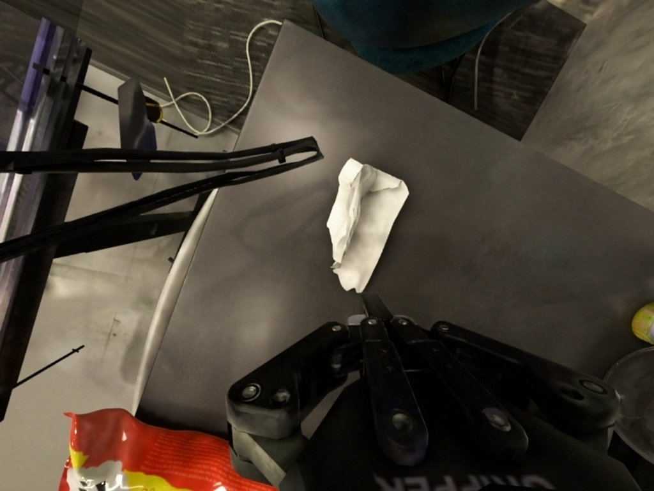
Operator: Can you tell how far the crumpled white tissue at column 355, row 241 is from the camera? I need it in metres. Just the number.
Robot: 0.233
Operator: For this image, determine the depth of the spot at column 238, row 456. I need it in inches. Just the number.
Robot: 2.9
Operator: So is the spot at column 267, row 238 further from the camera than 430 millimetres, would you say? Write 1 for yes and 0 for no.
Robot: 0
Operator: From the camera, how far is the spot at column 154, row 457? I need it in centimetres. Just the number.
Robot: 24.9
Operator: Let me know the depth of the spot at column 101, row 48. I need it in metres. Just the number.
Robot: 0.971
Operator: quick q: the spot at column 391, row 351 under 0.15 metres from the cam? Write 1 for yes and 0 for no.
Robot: 1
